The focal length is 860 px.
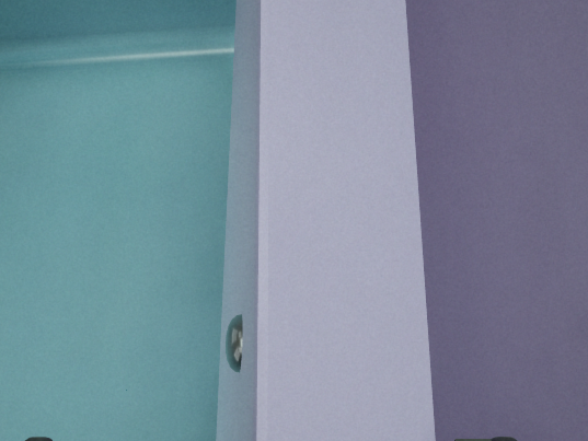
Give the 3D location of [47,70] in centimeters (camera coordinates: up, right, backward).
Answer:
(7.3, -12.0, -41.7)

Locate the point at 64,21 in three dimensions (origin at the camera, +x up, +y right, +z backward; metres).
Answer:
(0.094, -0.108, -0.404)

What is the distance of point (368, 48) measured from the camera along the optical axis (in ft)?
0.39

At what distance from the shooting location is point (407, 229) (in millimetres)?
109

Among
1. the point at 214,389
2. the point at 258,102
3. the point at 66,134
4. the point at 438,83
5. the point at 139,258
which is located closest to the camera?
the point at 258,102

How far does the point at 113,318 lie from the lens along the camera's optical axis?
363mm

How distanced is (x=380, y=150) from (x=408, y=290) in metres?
0.02

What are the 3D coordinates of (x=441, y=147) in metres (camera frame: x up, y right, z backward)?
(0.017, 0.034, -0.201)

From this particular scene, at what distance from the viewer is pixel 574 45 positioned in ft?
0.49

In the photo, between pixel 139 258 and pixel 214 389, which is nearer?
pixel 214 389

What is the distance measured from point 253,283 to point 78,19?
0.34 m

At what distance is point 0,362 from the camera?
352 millimetres

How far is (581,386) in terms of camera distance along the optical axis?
14.2 cm

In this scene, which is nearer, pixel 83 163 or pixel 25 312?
pixel 25 312

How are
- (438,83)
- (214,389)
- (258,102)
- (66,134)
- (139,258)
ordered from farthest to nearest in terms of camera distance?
1. (66,134)
2. (139,258)
3. (214,389)
4. (438,83)
5. (258,102)

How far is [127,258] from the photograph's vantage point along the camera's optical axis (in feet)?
1.23

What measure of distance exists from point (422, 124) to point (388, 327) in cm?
11.8

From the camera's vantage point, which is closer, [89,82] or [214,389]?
[214,389]

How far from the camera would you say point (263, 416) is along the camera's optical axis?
0.09 metres

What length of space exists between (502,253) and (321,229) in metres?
0.08

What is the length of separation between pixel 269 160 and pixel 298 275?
1.5 centimetres

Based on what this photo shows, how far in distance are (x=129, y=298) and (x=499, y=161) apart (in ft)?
0.75

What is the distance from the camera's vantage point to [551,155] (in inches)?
6.08
